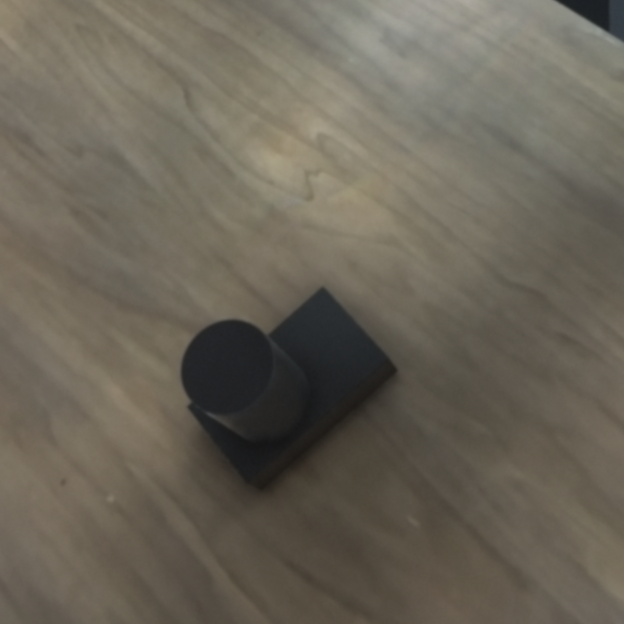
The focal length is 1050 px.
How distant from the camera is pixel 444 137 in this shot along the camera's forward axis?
71.0 centimetres

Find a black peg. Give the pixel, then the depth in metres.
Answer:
(257, 396), 0.574 metres

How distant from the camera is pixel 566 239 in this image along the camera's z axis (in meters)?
0.665

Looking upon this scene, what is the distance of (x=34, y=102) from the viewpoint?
815 mm

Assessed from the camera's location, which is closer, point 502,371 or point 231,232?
point 502,371

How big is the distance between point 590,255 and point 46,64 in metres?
0.445

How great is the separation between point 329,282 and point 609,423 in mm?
200

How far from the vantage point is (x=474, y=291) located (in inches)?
26.36

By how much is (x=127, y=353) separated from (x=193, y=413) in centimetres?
8.7

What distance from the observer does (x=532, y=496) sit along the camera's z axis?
61.9 centimetres

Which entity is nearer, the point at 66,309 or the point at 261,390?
the point at 261,390

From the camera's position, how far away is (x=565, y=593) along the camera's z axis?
597 mm

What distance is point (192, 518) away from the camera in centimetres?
67.1

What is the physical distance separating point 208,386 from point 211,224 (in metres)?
0.185

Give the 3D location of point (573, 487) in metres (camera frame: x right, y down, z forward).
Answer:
(0.152, 0.102, 0.615)

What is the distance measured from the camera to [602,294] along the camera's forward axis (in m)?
0.647

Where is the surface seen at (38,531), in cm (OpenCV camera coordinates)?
(-18.3, 14.7, 69.6)

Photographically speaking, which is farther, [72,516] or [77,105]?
[77,105]
